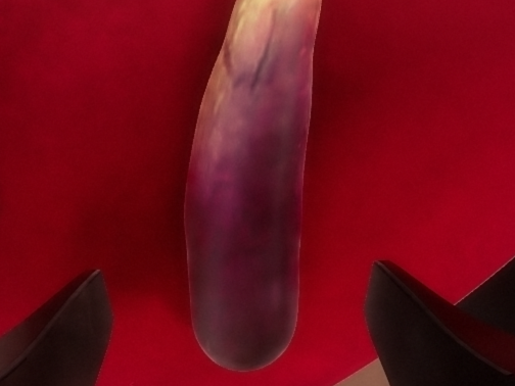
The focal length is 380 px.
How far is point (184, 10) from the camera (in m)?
0.104
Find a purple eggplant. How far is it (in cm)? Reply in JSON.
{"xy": [259, 88], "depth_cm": 8.9}
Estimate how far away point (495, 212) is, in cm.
16.3
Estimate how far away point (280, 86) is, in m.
0.089
